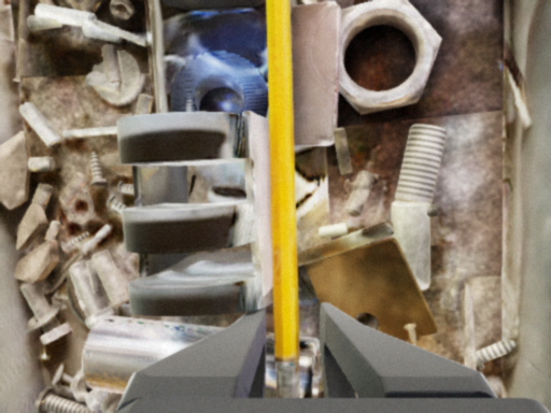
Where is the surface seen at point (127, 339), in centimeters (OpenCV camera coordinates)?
(-5.2, 4.7, 16.9)

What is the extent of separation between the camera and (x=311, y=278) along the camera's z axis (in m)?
0.173

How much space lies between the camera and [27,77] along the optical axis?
0.204m

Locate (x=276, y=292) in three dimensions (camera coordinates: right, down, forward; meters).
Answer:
(0.000, 0.027, 0.150)

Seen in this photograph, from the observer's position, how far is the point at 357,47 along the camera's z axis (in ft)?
0.574

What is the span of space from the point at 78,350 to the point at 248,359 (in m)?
0.143

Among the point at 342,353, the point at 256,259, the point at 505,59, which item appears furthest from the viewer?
the point at 505,59

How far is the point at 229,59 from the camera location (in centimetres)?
16.9

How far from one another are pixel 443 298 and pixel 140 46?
0.155 meters

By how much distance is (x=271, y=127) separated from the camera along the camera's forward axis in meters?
0.154

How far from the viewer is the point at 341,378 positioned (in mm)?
138

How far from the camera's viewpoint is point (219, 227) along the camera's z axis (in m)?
0.127

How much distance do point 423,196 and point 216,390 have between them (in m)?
0.105

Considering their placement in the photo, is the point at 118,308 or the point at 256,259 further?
the point at 118,308

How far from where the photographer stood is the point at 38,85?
203 millimetres

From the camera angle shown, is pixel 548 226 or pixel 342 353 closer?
pixel 342 353

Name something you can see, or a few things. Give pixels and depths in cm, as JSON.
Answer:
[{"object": "large hex nut", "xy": [377, 12], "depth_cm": 16.1}]

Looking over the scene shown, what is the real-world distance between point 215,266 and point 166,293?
0.039 m
